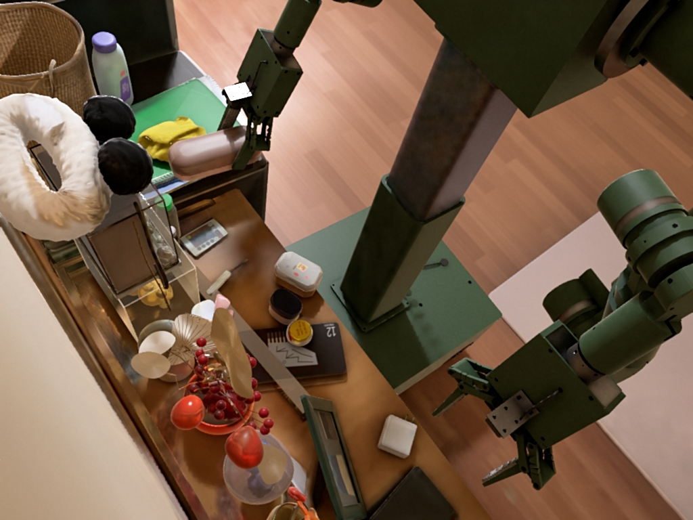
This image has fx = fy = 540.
the white charger plug at [398, 437] depth (m): 0.93
depth of the flat black box at [308, 363] (m): 0.98
farther object (the fluffy headband at [44, 212] | the glasses case at [210, 148]): glasses case
the point at [586, 236] distance from viewpoint (m): 2.33
the point at [122, 62] z-depth (m): 1.06
the point at [369, 105]-the point at [487, 426] closer to camera: point at [487, 426]
viewer distance to the point at [559, 248] (m): 2.27
range to the point at [334, 183] (m): 2.24
